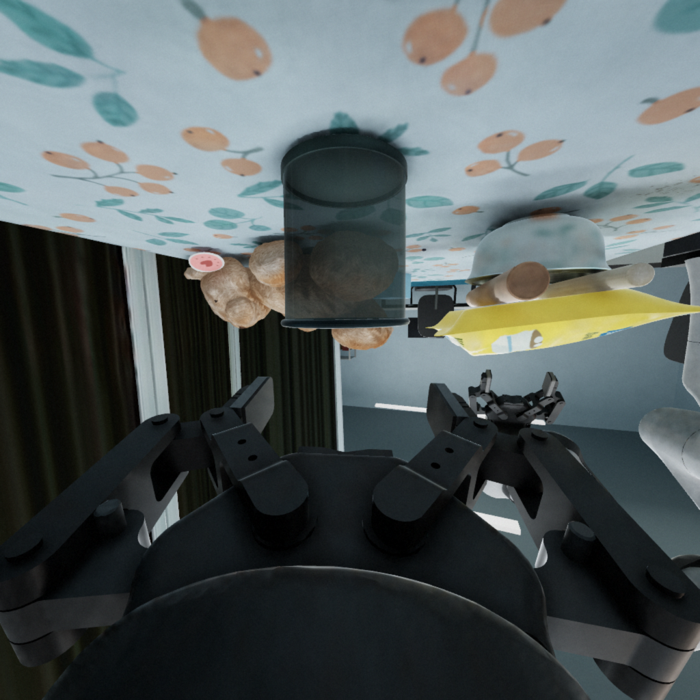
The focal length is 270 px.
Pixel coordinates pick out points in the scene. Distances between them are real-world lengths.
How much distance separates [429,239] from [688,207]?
238mm

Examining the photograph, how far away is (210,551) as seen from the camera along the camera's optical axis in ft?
0.185

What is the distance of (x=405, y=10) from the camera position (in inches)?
3.43

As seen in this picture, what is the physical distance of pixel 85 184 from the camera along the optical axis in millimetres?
200

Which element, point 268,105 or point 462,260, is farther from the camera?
point 462,260

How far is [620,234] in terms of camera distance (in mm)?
348

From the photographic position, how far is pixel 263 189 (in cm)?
20.9

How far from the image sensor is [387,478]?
0.215 feet

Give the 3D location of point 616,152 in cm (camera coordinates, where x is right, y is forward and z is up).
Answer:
(16.3, 16.6, 12.1)

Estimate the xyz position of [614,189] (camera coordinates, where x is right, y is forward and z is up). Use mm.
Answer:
(211, 217, 128)

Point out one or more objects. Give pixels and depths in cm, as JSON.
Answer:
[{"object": "black cup", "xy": [366, 190], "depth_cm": 14.8}, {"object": "thick brown wooden rod", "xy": [525, 285], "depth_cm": 19.4}, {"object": "brown teddy bear", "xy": [222, 285], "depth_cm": 42.3}]

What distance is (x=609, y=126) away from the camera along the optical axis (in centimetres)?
14.3

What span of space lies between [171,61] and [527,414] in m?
0.580

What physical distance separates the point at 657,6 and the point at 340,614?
177mm

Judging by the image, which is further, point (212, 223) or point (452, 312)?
point (452, 312)

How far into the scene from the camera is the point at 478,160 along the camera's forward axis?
17.3cm

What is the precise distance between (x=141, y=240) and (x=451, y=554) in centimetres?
44.6

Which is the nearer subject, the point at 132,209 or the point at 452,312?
the point at 132,209
